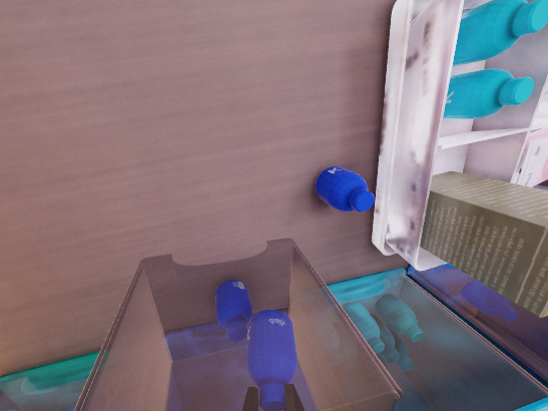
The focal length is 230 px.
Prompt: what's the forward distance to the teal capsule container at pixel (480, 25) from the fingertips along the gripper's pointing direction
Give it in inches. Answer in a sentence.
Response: Depth-wise, along the approach, the teal capsule container at pixel (480, 25) lies in front of the fingers by 1.2 inches.

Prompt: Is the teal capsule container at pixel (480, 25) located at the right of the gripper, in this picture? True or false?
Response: True

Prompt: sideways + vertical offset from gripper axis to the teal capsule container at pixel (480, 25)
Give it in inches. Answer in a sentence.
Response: To line the gripper up with the teal capsule container at pixel (480, 25) in its own frame, it should move 4.2 inches right and 7.4 inches up.

